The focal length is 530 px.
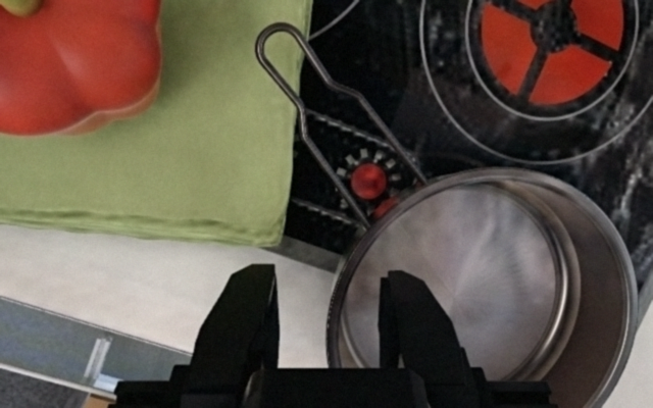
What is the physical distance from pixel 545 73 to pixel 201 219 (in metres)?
0.123

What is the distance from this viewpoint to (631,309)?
16.3 cm

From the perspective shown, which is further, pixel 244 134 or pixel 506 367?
pixel 506 367

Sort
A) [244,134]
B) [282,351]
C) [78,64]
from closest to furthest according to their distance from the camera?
[78,64], [244,134], [282,351]

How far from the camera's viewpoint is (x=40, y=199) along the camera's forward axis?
15.6 centimetres

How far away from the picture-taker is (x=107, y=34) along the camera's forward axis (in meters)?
0.101

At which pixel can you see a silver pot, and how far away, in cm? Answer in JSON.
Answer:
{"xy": [559, 279], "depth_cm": 18.9}

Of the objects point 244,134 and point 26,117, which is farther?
point 244,134

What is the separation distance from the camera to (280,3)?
155mm

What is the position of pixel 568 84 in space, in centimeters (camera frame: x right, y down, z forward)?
(8.2, -4.1, 17.8)

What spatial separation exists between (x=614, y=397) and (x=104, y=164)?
0.679 ft

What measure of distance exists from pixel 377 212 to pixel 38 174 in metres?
0.102

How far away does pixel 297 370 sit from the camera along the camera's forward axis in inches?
3.31

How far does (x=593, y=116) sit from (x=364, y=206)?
0.279 feet

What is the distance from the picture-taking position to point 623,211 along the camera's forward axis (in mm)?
190

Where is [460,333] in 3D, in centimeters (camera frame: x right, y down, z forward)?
(4.8, 4.6, 18.8)

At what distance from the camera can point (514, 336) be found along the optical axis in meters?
0.191

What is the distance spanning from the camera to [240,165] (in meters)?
0.162
